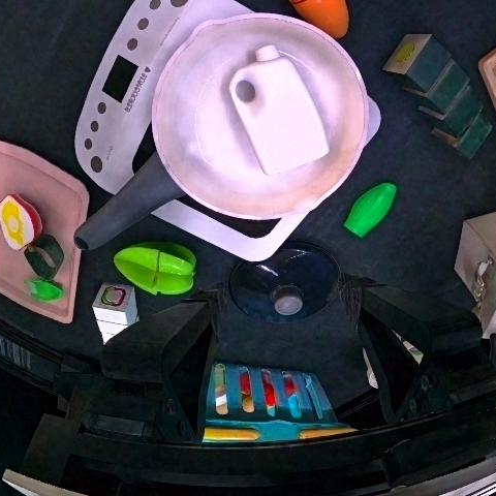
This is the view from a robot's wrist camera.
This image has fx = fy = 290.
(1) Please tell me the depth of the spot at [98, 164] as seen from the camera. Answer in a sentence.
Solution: The camera is 17.7 cm from the spot at [98, 164].
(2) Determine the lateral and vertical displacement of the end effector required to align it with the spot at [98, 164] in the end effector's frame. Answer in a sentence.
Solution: The alignment correction needed for the spot at [98, 164] in gripper coordinates is 12.5 cm to the left and 5.4 cm up.
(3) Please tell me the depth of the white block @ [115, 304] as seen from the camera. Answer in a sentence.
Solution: The camera is 26.5 cm from the white block @ [115, 304].
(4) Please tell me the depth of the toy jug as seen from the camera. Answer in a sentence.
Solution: The camera is 13.9 cm from the toy jug.
